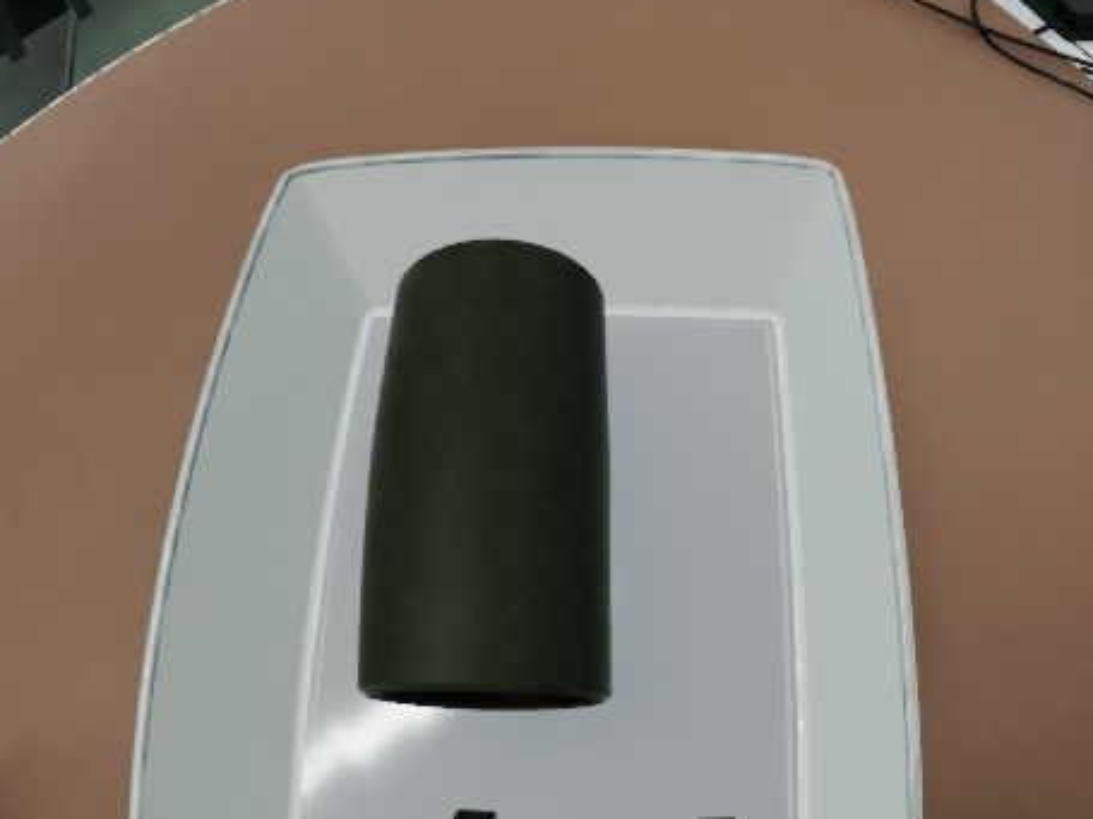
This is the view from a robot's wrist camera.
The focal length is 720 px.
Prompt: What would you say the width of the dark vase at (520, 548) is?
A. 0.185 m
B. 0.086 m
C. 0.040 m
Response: B.

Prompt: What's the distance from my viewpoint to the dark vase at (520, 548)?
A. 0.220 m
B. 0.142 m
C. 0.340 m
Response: A.

